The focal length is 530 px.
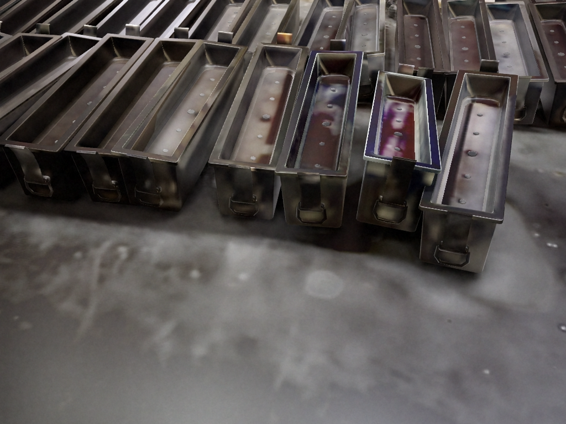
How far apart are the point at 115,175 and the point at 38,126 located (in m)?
0.06

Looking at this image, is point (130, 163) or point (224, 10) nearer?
point (130, 163)

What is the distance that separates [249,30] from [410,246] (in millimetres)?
226

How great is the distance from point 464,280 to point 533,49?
20.0 centimetres

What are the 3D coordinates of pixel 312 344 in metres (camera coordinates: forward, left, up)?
(0.203, -0.011, -0.050)

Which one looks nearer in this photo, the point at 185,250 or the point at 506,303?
the point at 506,303

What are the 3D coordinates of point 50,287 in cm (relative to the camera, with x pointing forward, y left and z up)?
(22.5, 9.8, -3.2)

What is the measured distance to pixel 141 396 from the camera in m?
0.18

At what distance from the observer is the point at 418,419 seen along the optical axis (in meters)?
0.18

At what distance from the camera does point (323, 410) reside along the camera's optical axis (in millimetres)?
181

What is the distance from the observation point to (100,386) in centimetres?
18.7

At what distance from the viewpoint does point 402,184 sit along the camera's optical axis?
22.4cm

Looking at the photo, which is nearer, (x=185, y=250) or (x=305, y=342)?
(x=305, y=342)

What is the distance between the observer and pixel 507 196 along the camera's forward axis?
0.935 feet

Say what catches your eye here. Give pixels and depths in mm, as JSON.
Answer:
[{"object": "small rectangular tray", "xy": [393, 134], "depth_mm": 280}]

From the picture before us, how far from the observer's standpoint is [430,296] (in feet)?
0.74

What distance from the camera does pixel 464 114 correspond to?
0.29 m

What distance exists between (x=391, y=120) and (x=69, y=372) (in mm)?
204
